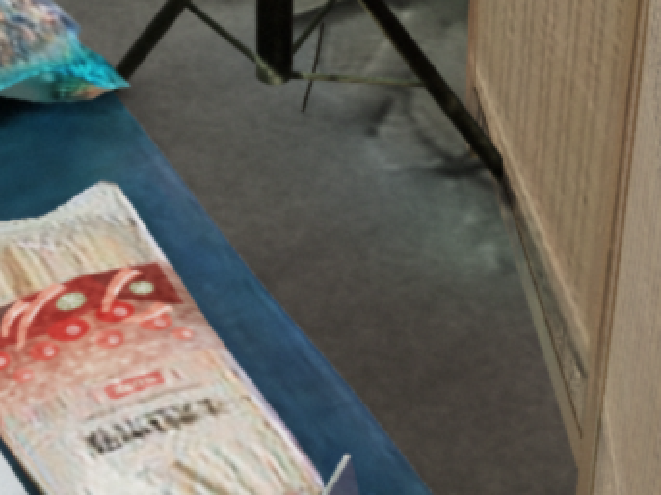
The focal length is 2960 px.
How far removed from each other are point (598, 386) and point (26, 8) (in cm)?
76.3

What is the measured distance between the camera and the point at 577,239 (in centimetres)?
222.5

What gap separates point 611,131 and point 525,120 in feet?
0.973

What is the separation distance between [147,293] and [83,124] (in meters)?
0.163

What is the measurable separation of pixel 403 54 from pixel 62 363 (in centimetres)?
107.7

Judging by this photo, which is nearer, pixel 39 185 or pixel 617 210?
pixel 39 185

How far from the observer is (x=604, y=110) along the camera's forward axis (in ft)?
6.891

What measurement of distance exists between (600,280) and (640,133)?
238 mm

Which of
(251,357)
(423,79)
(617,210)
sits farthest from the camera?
(423,79)

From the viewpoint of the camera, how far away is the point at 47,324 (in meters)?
1.388

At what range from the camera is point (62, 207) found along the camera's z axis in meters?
1.470

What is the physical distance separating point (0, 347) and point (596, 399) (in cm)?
89.7

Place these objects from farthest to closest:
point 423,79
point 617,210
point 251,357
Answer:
point 423,79 > point 617,210 > point 251,357

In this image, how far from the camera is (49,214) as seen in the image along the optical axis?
146.4cm

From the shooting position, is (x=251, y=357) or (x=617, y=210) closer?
(x=251, y=357)

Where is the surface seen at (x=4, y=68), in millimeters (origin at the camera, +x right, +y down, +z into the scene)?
(-168, -93, 1527)

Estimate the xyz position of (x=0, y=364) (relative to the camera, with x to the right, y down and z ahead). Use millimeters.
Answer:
(-153, 54, 1368)

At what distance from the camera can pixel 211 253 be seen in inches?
57.95

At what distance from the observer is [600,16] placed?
208.3 centimetres

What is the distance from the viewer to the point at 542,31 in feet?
7.471

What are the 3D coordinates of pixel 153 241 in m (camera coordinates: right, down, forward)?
(-0.087, -0.003, 1.457)

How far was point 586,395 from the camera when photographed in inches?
88.19
